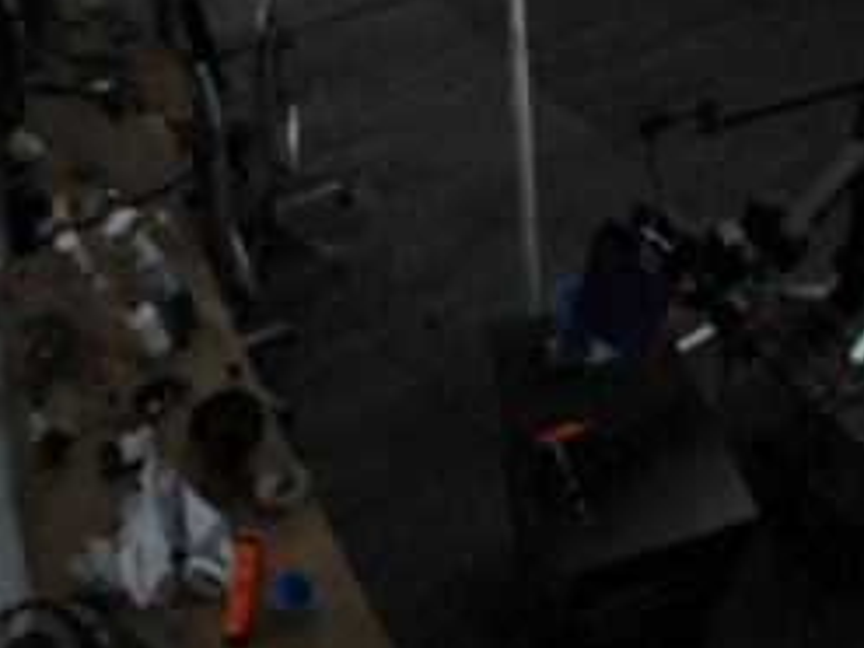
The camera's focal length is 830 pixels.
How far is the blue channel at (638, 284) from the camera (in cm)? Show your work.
Physical size ≈ 12.6 cm
Opposite edges: (588, 259), (678, 304)
Size in pixels = √((678 − 588)² + (304 − 259)²) = 101 px
Distance = focal length × physical size / size in pixels = 830 × 12.6 / 101 = 103.5 cm
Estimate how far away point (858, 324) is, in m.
1.48
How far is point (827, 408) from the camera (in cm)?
137.4
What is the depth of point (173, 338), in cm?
184.5
